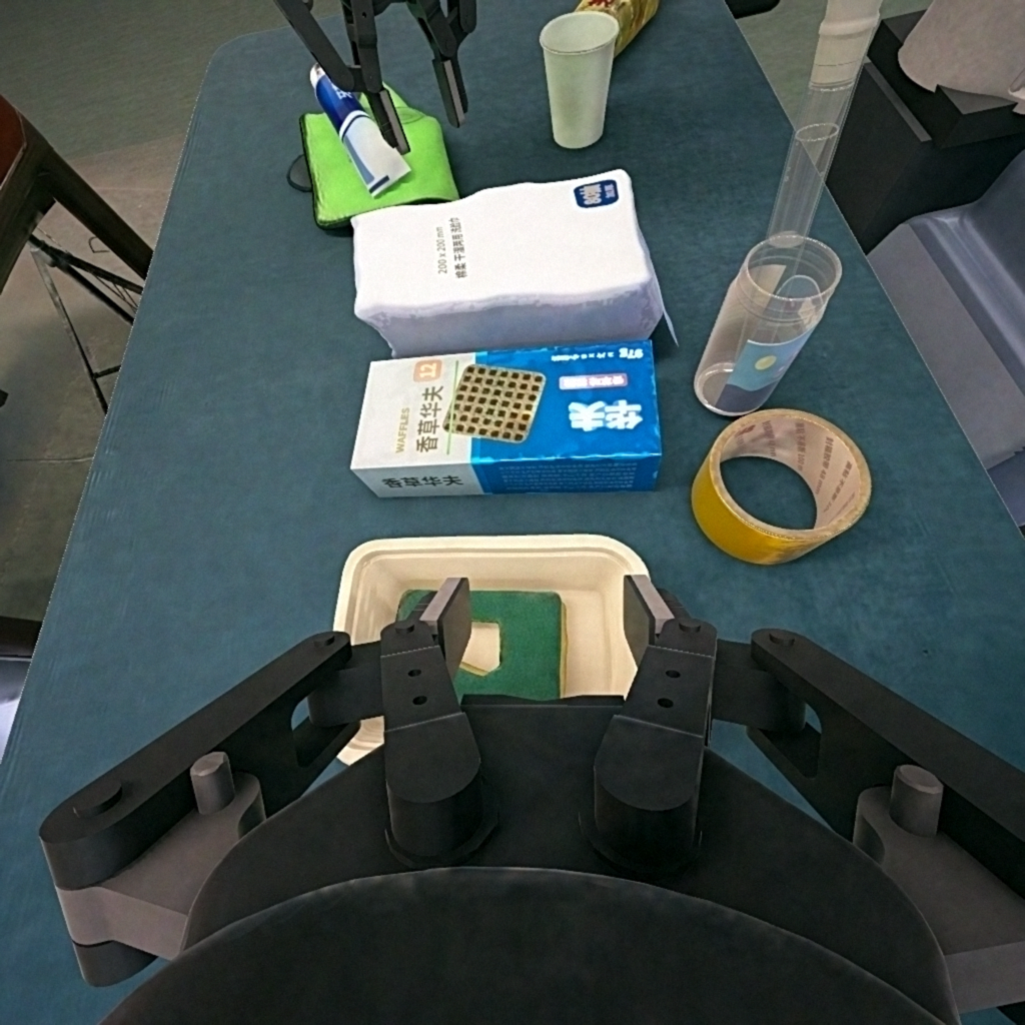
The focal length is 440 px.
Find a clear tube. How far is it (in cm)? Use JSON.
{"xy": [813, 136], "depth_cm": 20.7}
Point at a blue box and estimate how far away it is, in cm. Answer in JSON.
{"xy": [507, 414], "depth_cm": 30.9}
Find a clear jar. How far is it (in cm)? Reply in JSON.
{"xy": [734, 378], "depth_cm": 30.2}
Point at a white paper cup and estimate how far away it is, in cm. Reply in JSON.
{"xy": [575, 84], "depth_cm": 43.1}
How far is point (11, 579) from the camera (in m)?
1.272
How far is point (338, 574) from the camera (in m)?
0.340
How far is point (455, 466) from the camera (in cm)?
30.6
